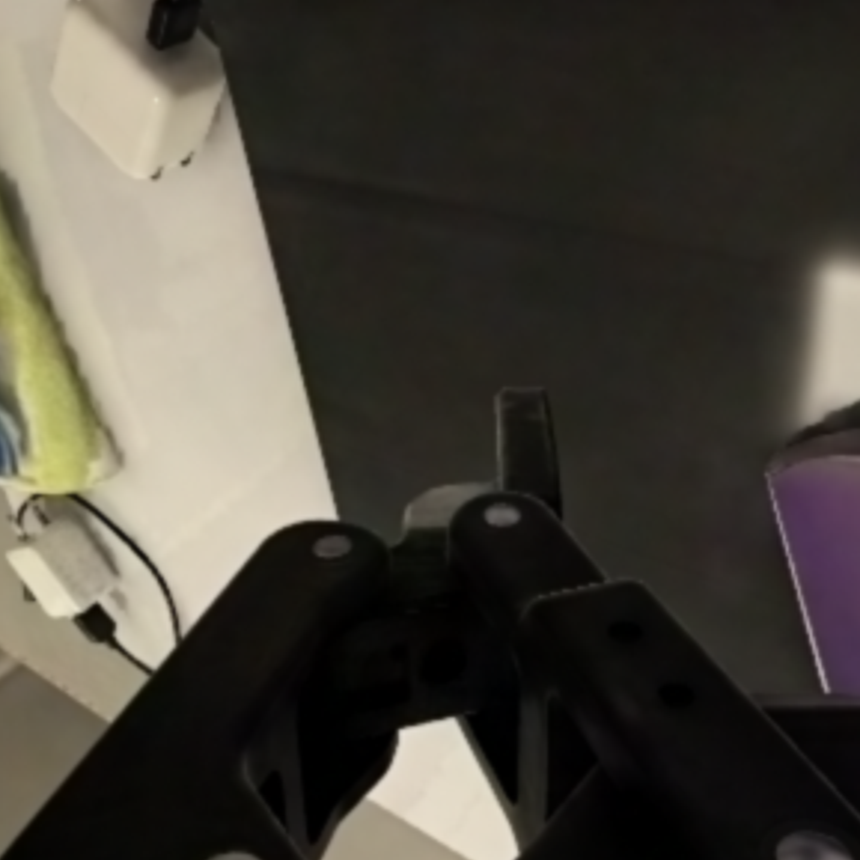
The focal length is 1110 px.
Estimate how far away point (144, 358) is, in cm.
45.5
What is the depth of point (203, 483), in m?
0.478
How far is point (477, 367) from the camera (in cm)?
31.2
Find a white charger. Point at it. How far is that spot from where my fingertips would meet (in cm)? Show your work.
Where the fingertips would meet: at (709, 435), depth ≈ 17.2 cm
White charger: at (90, 69), depth ≈ 32.8 cm
Forward = object depth - fingertip depth = 32.8 - 17.2 = 15.6 cm
Right of the fingertips ≈ -15.2 cm
Down from the fingertips ≈ -9.2 cm
Total distance = sqrt(forward^2 + right^2 + down^2) = sqrt(15.6^2 + (-15.2)^2 + (-9.2)^2) = 23.6 cm
